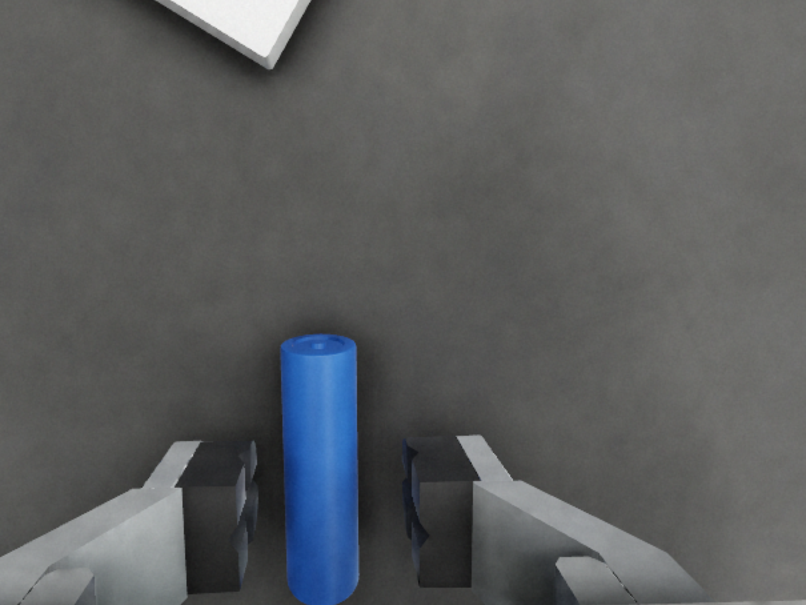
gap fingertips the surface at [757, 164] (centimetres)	11.1
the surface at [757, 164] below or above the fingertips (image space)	above
